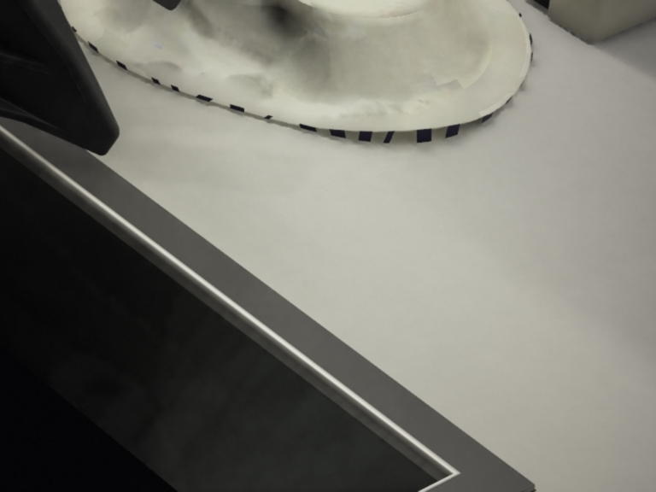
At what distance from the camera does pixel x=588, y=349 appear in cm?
Approx. 94.7 cm.
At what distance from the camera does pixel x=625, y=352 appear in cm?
Approx. 94.8 cm.
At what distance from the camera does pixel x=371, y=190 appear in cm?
Approx. 100.4 cm.
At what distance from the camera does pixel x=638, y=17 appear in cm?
Approx. 110.5 cm.
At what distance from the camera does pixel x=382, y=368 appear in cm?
Approx. 92.8 cm.
